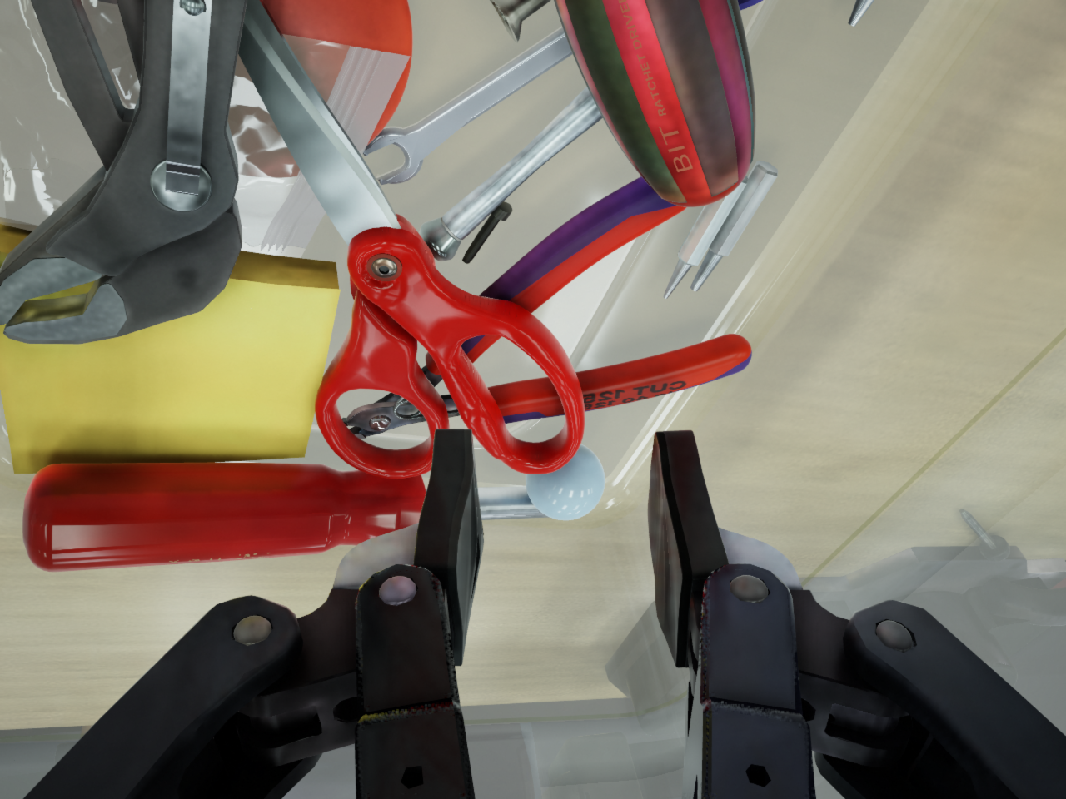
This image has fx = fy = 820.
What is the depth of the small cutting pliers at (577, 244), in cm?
21.3
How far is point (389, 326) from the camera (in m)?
0.205
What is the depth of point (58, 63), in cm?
14.1
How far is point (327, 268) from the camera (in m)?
0.203
